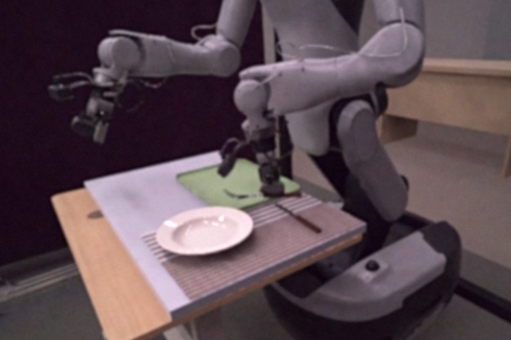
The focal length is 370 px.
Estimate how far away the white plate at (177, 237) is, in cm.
81.2
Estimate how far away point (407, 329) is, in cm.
121.3
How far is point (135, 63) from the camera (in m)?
0.977
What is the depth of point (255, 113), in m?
0.814
